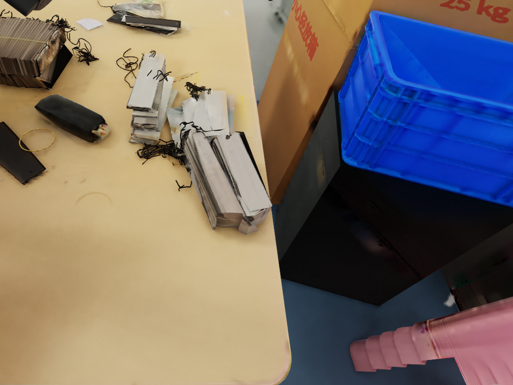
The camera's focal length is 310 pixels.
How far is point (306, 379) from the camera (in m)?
0.955
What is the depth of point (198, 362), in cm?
31.9
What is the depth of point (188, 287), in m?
0.367
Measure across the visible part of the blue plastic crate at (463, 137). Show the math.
Physical size: about 36.8 cm
Edge pixels: (428, 186), (465, 30)
Apparent size = sqrt((465 - 428)^2 + (186 - 30)^2) = 160 px
